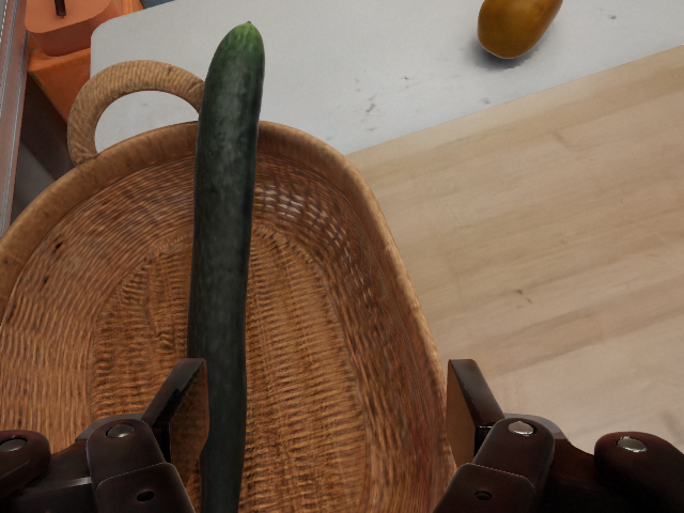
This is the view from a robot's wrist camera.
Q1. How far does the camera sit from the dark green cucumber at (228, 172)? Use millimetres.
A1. Roughly 377 millimetres.

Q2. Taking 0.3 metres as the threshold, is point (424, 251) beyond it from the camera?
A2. yes

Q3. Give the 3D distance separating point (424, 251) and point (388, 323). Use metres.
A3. It's about 0.083 metres.

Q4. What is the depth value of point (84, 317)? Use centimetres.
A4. That's 43.7 centimetres.

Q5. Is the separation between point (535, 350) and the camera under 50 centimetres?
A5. yes

